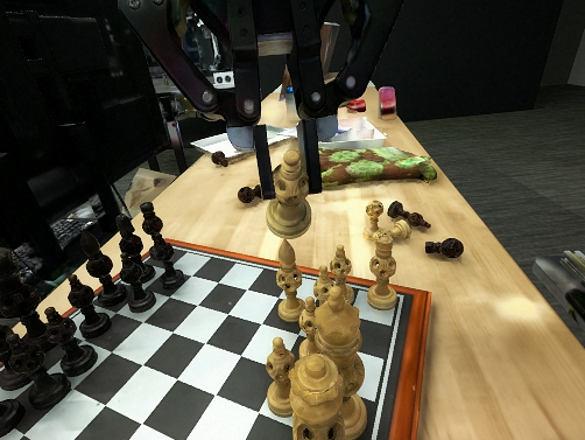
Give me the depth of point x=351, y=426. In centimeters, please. 22.1 cm
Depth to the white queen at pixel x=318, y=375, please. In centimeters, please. 15.4 cm
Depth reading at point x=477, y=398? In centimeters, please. 26.3 cm
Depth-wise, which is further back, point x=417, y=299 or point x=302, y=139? point x=417, y=299
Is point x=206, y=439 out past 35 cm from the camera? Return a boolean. false
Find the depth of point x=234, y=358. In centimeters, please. 29.0 cm
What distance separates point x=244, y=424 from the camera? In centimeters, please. 23.9 cm
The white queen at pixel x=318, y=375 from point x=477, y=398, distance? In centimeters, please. 18.9 cm
